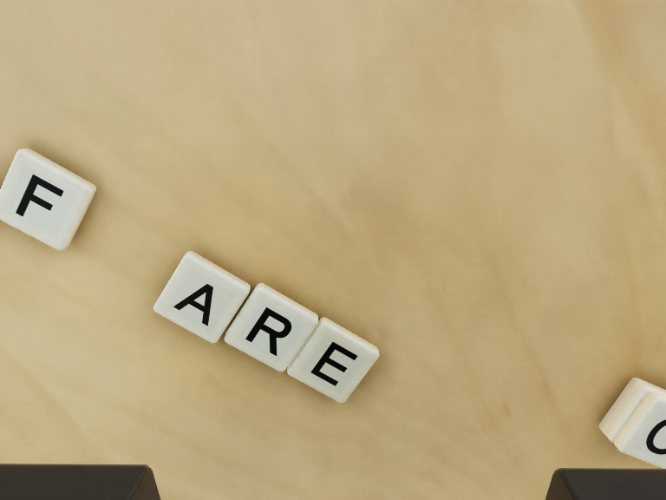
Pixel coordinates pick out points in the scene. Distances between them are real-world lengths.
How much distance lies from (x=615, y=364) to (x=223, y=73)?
131 mm

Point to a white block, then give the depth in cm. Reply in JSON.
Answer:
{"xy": [54, 218], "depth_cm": 12.8}

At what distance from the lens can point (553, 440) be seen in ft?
0.516

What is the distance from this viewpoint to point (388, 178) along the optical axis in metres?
0.131

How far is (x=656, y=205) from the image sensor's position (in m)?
0.135

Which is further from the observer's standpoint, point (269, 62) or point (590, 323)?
point (590, 323)

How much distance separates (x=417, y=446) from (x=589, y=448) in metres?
0.052

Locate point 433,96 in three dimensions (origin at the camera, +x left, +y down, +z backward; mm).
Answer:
(-24, -36, -125)

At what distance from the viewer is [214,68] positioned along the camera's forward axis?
122 millimetres

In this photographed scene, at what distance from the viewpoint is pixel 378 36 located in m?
0.121

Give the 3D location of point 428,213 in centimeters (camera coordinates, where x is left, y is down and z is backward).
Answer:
(-2.4, -0.9, -13.4)

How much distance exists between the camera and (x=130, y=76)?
122 millimetres

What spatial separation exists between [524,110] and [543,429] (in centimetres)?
9.2

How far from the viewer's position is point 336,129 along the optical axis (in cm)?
12.7

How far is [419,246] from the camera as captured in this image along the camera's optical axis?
13.7 centimetres

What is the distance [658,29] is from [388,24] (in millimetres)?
62

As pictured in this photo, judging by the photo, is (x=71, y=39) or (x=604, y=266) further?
(x=604, y=266)
